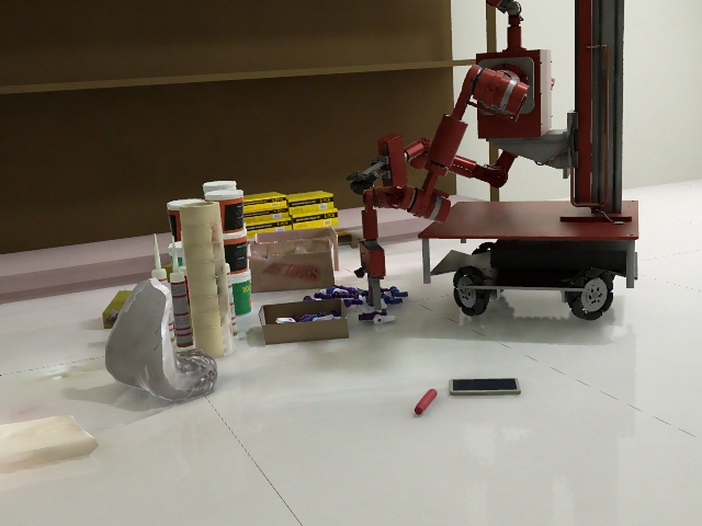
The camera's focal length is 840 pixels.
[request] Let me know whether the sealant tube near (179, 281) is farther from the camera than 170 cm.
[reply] Yes.
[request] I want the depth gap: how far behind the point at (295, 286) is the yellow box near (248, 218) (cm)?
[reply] The gap is 43 cm.
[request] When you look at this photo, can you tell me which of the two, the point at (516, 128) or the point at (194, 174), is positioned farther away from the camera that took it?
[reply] That's the point at (194, 174).
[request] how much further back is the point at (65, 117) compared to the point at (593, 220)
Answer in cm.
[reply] It's 94 cm farther away.
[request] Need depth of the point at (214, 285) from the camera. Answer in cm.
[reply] Looks like 214 cm.
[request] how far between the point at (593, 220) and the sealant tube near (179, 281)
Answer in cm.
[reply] Roughly 113 cm in a straight line.
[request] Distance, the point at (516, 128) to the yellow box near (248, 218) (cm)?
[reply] approx 132 cm
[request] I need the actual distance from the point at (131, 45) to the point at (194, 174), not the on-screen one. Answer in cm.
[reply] Around 56 cm.
